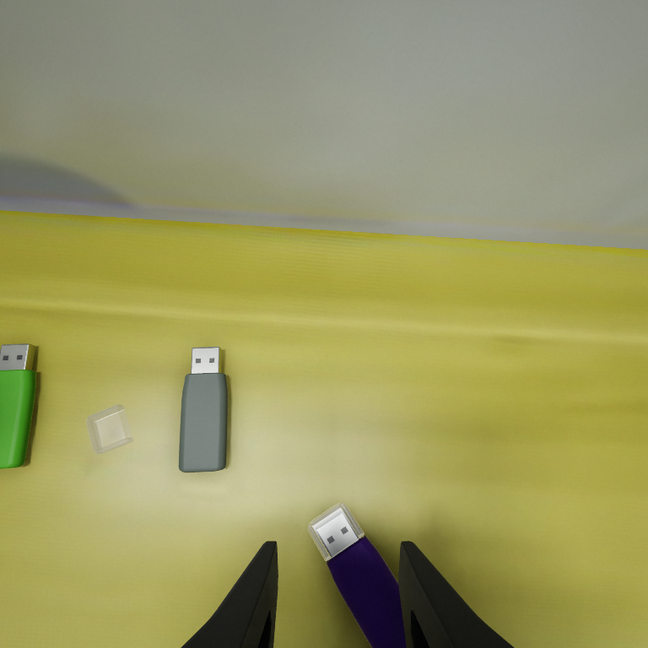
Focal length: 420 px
the grey usb drive at pixel [200, 441] z distance from camera: 16.6 cm
nearer of the spot at [257, 600] and the spot at [185, 438]: The spot at [257, 600]
3D dist the grey usb drive at pixel [200, 441] to the spot at [8, 368]: 8.8 cm
